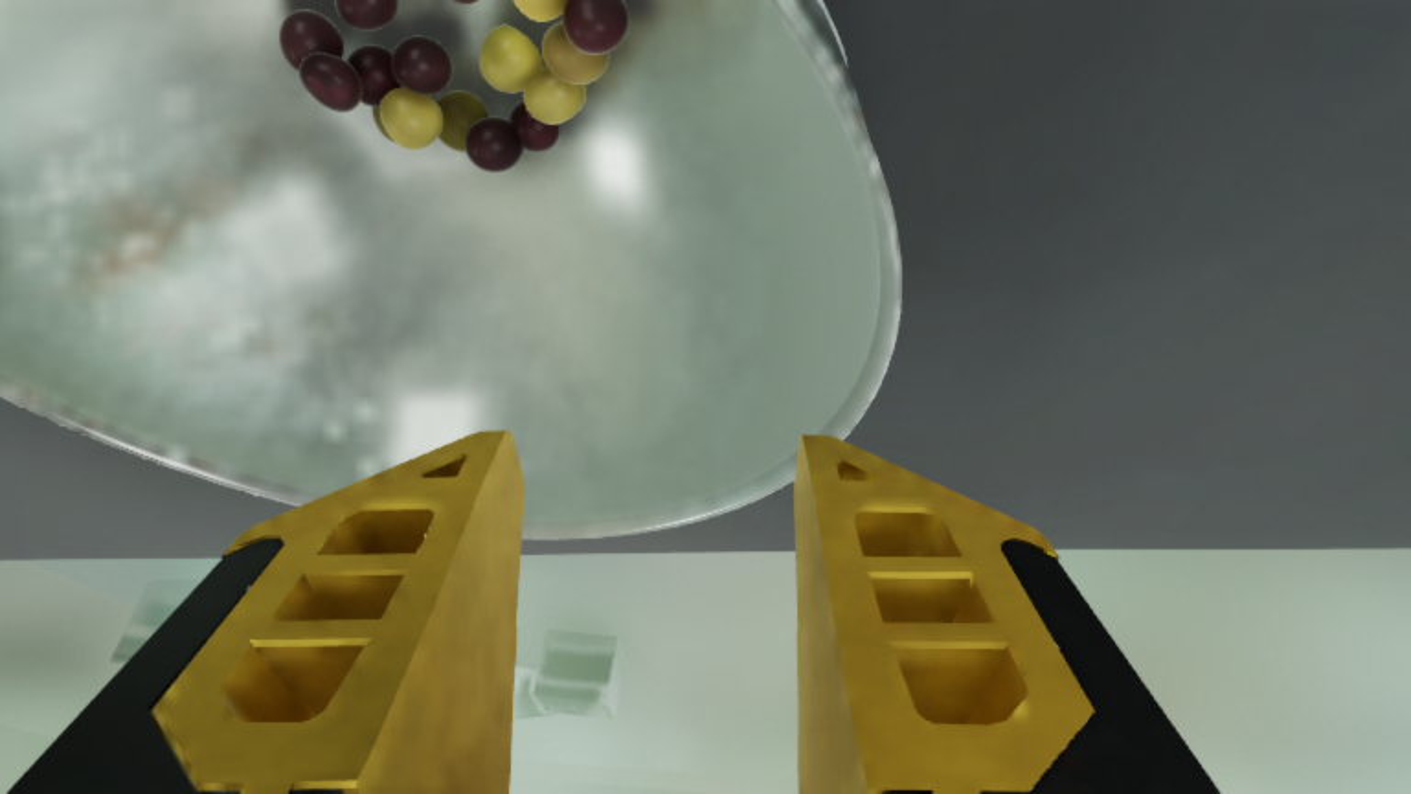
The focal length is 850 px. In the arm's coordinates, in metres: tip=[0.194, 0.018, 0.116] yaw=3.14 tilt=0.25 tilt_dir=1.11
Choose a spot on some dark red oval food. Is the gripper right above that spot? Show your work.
Dark red oval food: pixel (296, 37)
Going straight down, the gripper lands at: (724, 48)
Error right in the picture: about -0.101 m
Error up in the picture: about -0.012 m
Picture right, in the arm's axes = (cos(yaw), sin(yaw)) = (cos(3.14), sin(3.14)) = (-1.000, 0.002)
Picture up, in the arm's axes = (-sin(yaw), cos(yaw)) = (-0.002, -1.000)
Move = error right * picture right + error up * picture up = -0.101 * (-1.000, 0.002) + (-0.012) * (-0.002, -1.000) = (0.101, 0.012) m
New position = tip + move = (0.194, 0.018) + (0.101, 0.012) = (0.295, 0.030) m
Distance to move = sqrt(0.101^2 + 0.012^2) = 0.102 m
Lined up (within 0.02 m)? 0.102 >= 0.02, so no
